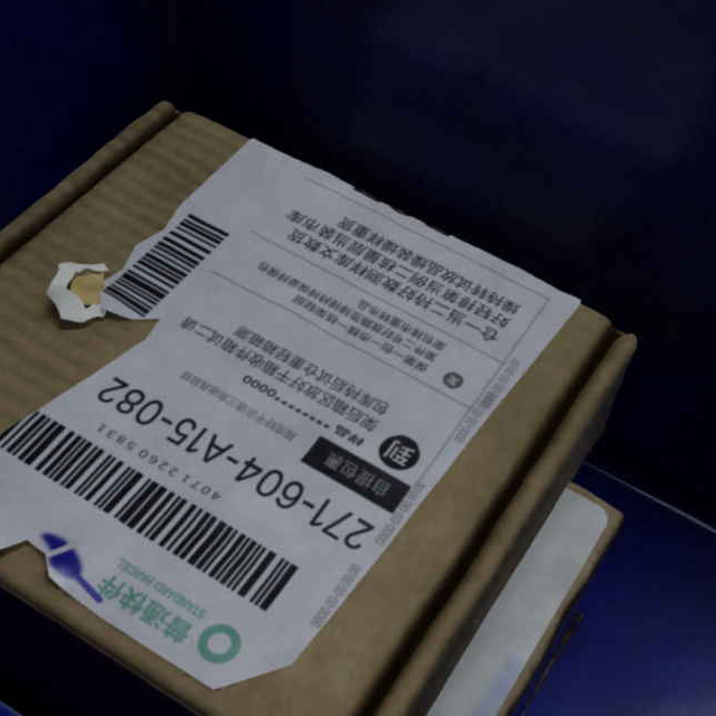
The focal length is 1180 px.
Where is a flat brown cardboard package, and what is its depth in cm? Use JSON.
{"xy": [147, 488], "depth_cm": 18.6}
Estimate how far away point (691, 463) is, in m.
0.275
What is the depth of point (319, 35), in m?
0.248
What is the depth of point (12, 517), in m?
0.180
